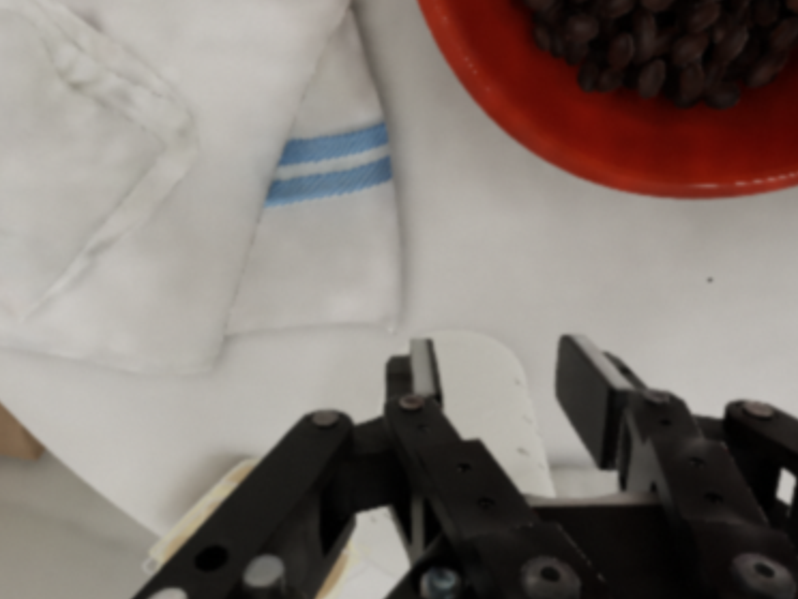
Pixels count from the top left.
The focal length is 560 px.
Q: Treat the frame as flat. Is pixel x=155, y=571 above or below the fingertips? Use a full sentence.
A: In the frame, pixel x=155, y=571 is below the fingertips.
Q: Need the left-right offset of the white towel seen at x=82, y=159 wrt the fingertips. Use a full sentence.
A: Compared with the fingertips, the white towel seen at x=82, y=159 sits off to the side by 14.9 centimetres left.
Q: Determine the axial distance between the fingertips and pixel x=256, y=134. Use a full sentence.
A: The forward offset of pixel x=256, y=134 from the gripper's fingertips along the gripper's axis is 6.4 centimetres.
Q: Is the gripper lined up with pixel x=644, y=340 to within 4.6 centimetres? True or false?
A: false
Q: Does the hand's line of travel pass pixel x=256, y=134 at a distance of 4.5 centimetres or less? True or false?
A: false
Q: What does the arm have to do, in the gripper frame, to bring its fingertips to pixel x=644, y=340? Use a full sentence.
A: In the end effector's own frame, reaching pixel x=644, y=340 takes a move of 8.7 centimetres right, 2.9 centimetres down and 8.4 centimetres forward.
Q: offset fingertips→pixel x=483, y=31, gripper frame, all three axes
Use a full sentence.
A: Measured from the fingertips in the gripper frame, pixel x=483, y=31 lies 0.6 centimetres left, 9.2 centimetres up and 0.6 centimetres forward.
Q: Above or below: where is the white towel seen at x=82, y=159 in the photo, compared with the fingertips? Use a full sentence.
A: The white towel seen at x=82, y=159 appears above the fingertips in the photo.
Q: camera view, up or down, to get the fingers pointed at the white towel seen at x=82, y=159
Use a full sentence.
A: To be aimed dead at the white towel seen at x=82, y=159, I should move in my camera view up.
